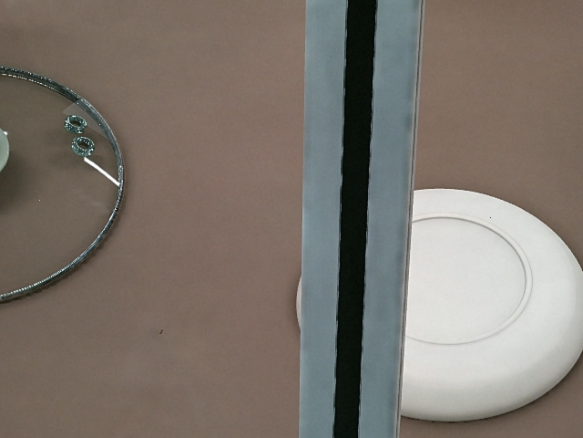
The estimated depth of the clear glass pot lid at (x=29, y=133) from the camera is 6.4ft.
The estimated depth of the point at (x=385, y=289) from the camera is 3.6ft.
The estimated depth of the point at (x=144, y=168) from the camera is 6.5ft.
The estimated depth of the point at (x=130, y=33) from the camera is 6.8ft.
